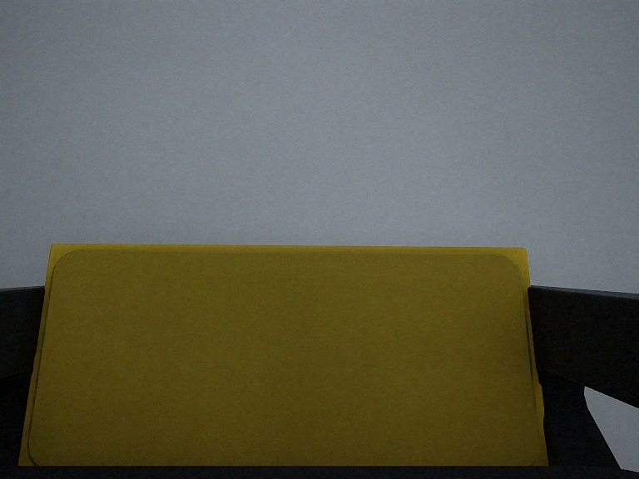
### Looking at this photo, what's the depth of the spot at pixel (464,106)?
17.3 centimeters.

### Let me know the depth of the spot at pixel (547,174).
16.7 centimeters.

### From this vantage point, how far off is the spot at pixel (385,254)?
8.6 centimeters.

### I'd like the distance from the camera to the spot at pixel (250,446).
7.8 centimeters.

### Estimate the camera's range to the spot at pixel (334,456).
7.7 centimeters.

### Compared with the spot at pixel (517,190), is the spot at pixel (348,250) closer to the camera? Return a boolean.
True

